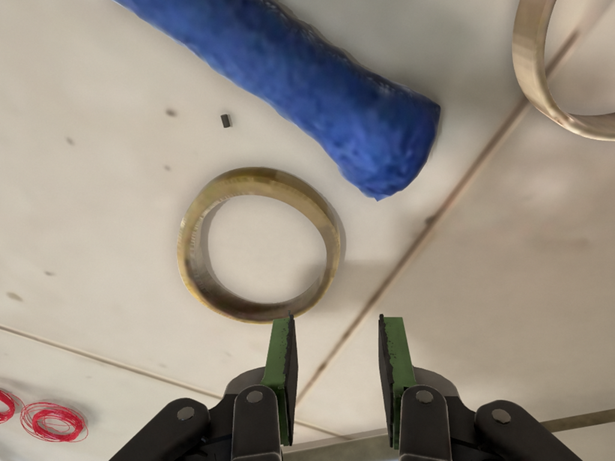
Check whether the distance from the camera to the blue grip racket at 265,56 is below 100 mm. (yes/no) No
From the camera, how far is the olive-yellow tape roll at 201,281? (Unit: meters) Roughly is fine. 0.21 m
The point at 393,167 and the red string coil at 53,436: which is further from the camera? The red string coil at 53,436
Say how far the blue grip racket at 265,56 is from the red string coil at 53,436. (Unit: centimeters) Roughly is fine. 34 cm
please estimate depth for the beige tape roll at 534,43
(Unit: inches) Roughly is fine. 5 in
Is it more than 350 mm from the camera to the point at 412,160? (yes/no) No
